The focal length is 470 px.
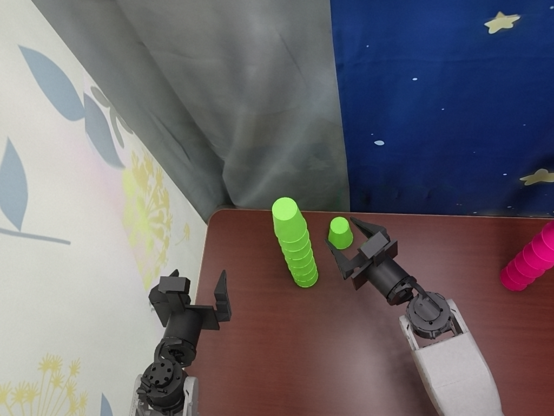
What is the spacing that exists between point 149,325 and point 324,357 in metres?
0.41

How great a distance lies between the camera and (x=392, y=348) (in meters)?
1.04

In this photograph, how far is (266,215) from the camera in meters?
1.22

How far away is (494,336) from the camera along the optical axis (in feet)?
3.33

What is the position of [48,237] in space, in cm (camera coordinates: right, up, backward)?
(-27.8, -3.6, -57.1)

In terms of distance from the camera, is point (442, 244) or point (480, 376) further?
point (442, 244)

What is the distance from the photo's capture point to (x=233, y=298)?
114.1cm

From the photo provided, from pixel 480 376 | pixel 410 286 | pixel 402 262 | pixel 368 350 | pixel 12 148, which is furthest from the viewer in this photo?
pixel 402 262

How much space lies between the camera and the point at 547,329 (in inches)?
39.60

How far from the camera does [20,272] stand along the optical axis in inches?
20.52

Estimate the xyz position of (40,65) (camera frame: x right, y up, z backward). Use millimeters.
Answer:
(-289, 174, -574)

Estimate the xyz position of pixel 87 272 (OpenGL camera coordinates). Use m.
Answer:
(-0.262, -0.089, -0.650)

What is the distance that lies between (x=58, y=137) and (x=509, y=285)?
943 mm

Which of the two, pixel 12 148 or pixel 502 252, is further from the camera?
pixel 502 252

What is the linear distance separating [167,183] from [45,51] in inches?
16.97

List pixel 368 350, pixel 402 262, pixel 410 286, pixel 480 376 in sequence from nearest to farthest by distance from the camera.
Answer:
1. pixel 480 376
2. pixel 410 286
3. pixel 368 350
4. pixel 402 262

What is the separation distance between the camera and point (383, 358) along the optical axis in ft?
3.39

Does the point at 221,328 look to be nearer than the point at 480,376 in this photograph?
No

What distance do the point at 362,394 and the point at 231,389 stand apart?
28.9 centimetres

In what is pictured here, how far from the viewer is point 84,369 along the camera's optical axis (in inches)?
26.69

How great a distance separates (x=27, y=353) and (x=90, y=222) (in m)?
0.18

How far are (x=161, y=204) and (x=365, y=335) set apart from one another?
535 mm

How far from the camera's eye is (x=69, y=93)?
2.069 feet
